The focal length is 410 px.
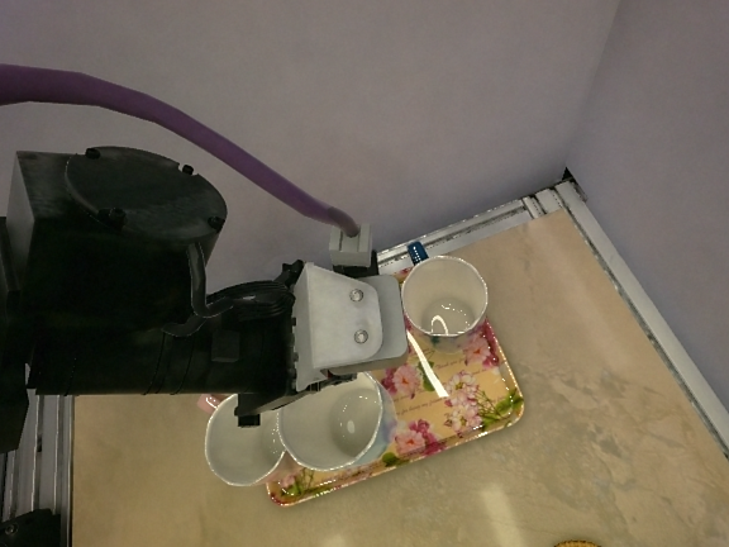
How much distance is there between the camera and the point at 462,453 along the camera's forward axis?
0.433 metres

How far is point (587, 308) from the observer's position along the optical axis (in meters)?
0.461

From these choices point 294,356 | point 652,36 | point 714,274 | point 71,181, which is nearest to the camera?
point 71,181

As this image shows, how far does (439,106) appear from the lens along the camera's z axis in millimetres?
400

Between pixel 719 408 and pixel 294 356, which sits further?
pixel 719 408

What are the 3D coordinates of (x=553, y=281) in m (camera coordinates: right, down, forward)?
(0.233, 0.010, 0.483)

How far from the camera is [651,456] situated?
390 millimetres

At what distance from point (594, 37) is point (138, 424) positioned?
67.8cm

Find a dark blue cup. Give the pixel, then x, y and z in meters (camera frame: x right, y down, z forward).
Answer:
[436,308], at (0.089, 0.043, 0.491)

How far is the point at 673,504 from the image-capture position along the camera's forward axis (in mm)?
370

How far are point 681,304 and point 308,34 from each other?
45.2cm

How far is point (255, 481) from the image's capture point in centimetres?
35.9

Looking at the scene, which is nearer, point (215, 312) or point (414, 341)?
point (215, 312)

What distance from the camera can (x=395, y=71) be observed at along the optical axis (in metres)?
0.352

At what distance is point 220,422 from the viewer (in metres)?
0.404

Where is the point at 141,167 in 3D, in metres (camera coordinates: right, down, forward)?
(-0.091, -0.043, 0.173)

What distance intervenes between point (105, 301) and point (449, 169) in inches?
16.07

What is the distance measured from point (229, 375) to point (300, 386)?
4.2 cm
